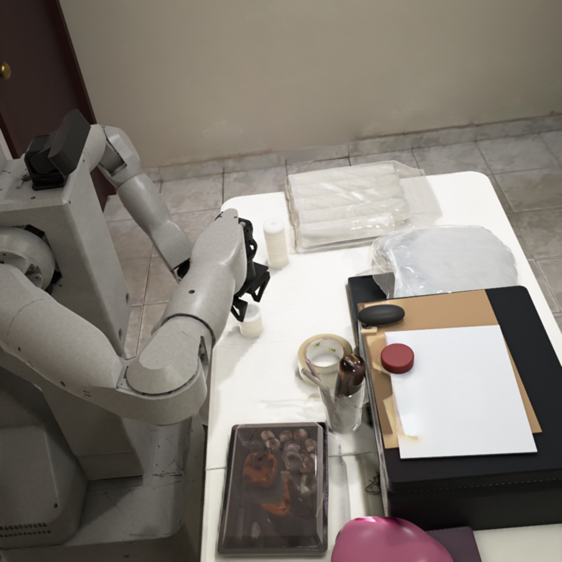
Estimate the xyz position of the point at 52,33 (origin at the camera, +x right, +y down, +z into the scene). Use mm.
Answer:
(-938, -1019, 2926)

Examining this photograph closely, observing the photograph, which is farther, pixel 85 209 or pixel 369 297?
pixel 369 297

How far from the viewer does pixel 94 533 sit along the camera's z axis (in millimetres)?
1813

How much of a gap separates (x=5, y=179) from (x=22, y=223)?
0.12 metres

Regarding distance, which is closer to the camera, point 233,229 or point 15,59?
point 233,229

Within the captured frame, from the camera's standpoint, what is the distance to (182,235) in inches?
78.89

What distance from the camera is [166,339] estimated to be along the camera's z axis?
3.546 feet

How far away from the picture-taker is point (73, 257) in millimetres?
1399

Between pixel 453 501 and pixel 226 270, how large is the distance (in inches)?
21.17

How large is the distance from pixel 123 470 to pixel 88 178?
820 mm

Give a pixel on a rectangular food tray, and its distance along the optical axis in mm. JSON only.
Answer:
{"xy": [325, 468], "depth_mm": 1276}

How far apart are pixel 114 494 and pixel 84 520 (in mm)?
97

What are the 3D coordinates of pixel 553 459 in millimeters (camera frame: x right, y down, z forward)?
(419, 274, 1094)

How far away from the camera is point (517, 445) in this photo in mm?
1111

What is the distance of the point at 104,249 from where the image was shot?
152.7 cm

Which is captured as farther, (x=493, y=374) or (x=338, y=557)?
(x=493, y=374)

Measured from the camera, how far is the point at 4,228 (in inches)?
53.06

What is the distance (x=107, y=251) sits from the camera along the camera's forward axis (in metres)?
1.55
